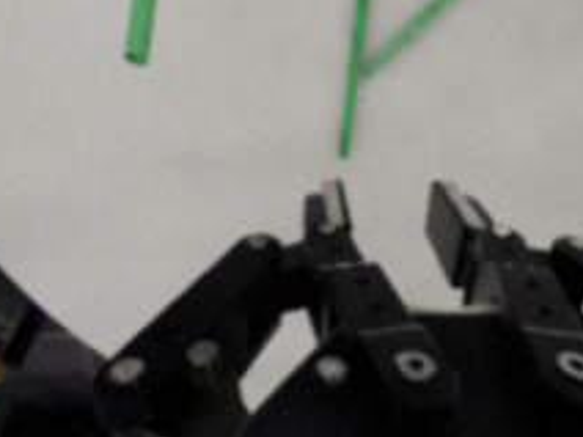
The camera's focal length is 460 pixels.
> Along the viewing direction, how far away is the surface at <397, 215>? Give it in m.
0.462 meters.
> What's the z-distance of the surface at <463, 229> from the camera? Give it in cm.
13.0 centimeters.
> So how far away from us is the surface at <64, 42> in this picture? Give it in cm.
37.2 centimeters.
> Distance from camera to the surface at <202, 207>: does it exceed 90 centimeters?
No.
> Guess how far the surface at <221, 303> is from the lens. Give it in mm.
98 millimeters.
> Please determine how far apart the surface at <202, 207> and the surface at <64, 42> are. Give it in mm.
180 millimeters.
